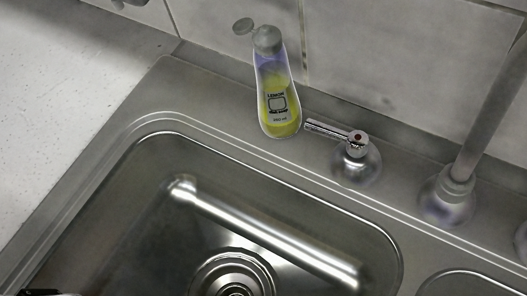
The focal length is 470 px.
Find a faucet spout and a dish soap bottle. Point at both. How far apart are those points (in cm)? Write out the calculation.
Faucet spout: at (484, 121), depth ≈ 35.4 cm
Dish soap bottle: at (282, 105), depth ≈ 51.0 cm
Offset across the image ≈ 14.8 cm
Depth offset = 51.0 − 35.4 = 15.6 cm
Total distance = √(offset across the image² + depth offset²) = √(14.8² + 15.6²) = 21.5 cm
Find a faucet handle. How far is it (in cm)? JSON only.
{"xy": [359, 144], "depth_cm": 47.5}
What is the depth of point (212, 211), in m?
0.671
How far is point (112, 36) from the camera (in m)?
0.693
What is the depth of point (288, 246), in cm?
63.0
